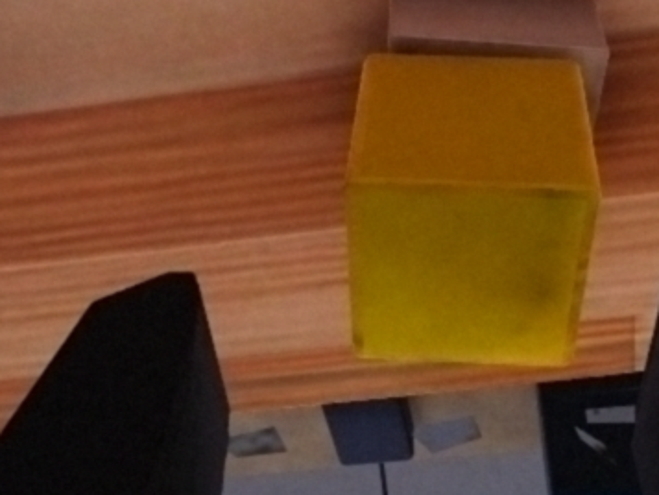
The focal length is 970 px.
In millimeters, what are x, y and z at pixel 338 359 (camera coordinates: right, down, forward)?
(2, 22, 194)

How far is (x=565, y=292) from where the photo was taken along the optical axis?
0.380 feet

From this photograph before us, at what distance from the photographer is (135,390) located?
8.7cm

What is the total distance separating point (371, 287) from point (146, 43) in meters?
0.057

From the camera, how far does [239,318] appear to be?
7.40 inches

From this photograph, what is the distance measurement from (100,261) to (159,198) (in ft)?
0.065

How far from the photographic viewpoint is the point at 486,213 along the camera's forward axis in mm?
109

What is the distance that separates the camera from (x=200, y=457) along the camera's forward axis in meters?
0.092

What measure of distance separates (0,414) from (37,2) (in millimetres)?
100

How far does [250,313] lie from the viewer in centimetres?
18.7

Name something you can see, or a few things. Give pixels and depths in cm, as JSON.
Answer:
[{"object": "plain wooden block", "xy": [412, 24], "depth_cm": 13.0}, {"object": "yellow block", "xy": [475, 172], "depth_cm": 10.9}]

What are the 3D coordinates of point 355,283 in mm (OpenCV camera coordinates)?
(3, 4, 119)

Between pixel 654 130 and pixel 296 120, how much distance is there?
0.058 metres

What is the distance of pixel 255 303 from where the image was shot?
7.28 inches

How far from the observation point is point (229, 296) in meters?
0.184
